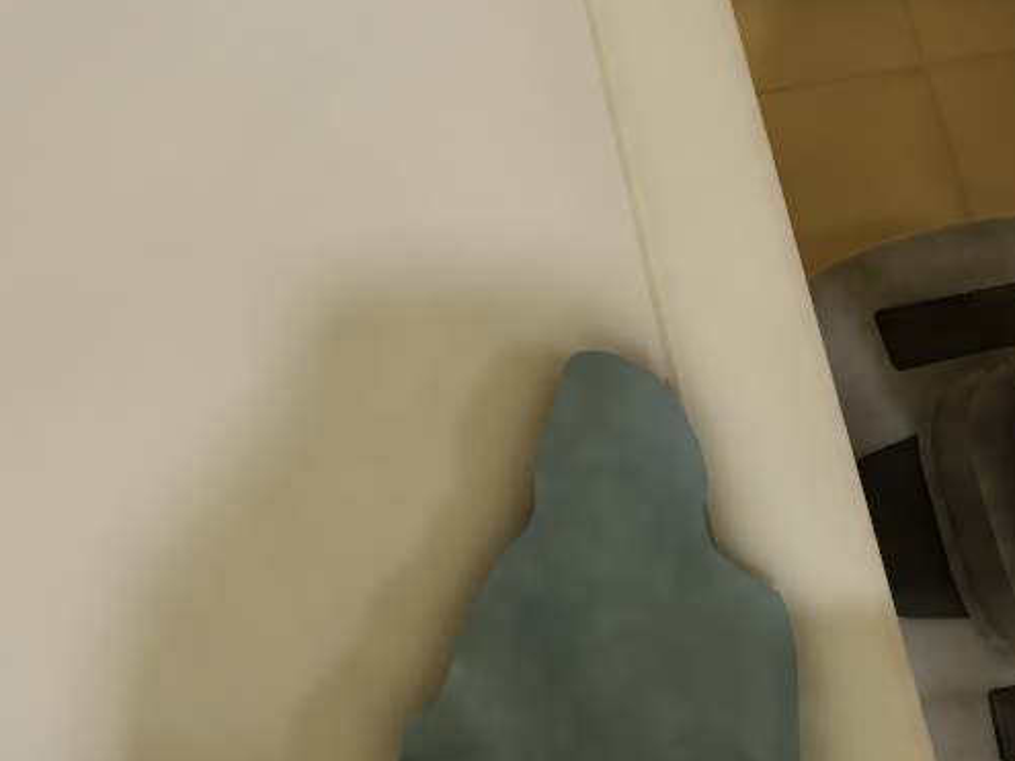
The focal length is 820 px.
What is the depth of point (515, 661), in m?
0.13
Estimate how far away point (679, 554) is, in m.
0.14
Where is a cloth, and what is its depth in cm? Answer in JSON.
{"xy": [657, 692], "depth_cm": 13.3}
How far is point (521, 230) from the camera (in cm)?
17.5
